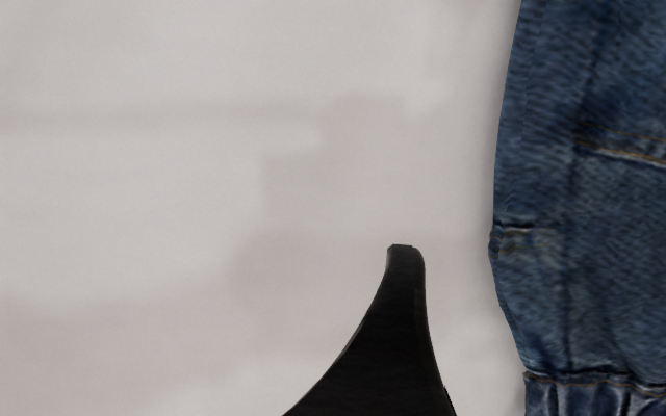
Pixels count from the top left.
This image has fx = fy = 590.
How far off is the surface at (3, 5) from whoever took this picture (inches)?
6.5 in

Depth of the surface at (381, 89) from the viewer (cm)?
17.0 cm

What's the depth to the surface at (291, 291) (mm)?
206 mm

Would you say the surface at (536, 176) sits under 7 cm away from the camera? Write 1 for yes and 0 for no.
0

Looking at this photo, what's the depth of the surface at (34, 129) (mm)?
183 mm

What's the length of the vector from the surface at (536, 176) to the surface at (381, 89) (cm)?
5.0 cm

